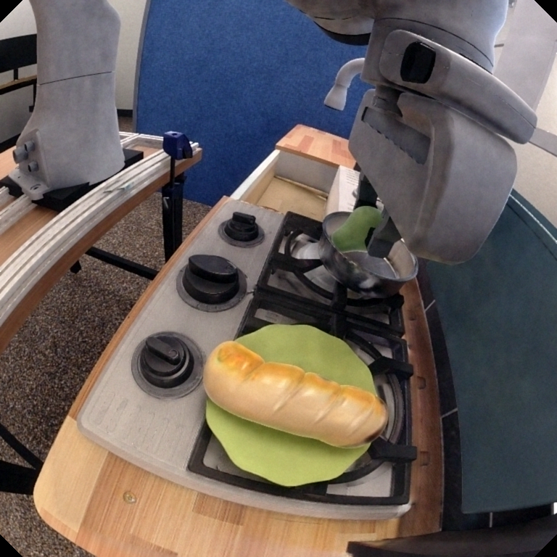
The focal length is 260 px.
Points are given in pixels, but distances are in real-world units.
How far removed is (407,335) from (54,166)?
17.53 inches

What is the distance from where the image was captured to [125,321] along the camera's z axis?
0.576 feet

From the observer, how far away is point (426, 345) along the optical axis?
0.231 meters

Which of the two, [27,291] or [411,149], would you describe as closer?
[411,149]

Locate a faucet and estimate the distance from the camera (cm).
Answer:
(332, 101), 36.1 cm

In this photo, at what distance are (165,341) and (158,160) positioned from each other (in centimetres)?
31.3

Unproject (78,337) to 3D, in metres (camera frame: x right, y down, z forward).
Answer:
(-0.620, 0.183, 0.628)

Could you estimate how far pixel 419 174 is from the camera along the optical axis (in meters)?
0.109

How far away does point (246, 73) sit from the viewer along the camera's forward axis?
0.776 m

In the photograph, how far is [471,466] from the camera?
9.4 centimetres

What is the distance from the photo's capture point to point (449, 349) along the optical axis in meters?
0.166

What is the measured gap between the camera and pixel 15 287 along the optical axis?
0.143 metres

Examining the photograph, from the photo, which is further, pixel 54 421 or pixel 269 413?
pixel 54 421

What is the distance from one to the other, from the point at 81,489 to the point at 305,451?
0.451 feet

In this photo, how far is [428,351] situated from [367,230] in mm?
142

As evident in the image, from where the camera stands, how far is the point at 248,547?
0.090 meters

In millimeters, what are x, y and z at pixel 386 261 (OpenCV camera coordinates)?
(113, -18, 258)

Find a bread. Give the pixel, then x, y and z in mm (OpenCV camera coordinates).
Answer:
(257, 382), at (-9, 44, 104)

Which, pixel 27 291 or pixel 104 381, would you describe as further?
pixel 27 291

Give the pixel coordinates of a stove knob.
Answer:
(173, 362)
